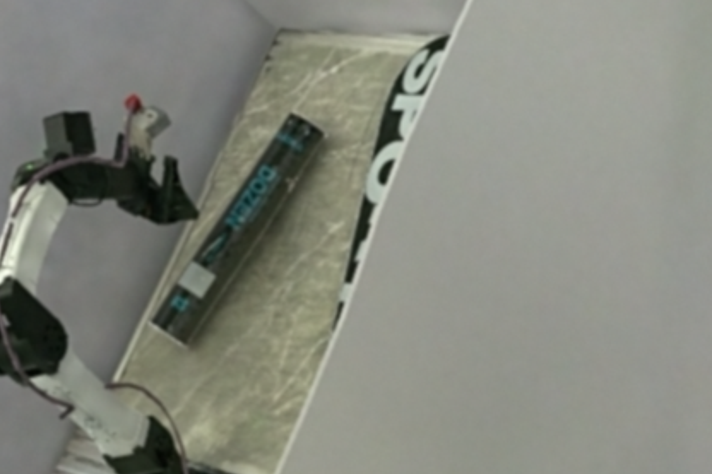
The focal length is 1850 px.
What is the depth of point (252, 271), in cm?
282.1
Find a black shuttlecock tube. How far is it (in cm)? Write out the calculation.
Pixel: (262, 197)
Opposite edges: (166, 335), (310, 121)
Size in pixels = √((310 − 166)² + (335 − 121)²) = 258 px
Physical size ≈ 39.0 cm
Distance from the camera = focal length × physical size / size in pixels = 1850 × 39.0 / 258 = 279.7 cm
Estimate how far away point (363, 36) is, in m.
2.953
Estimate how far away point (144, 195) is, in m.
2.644
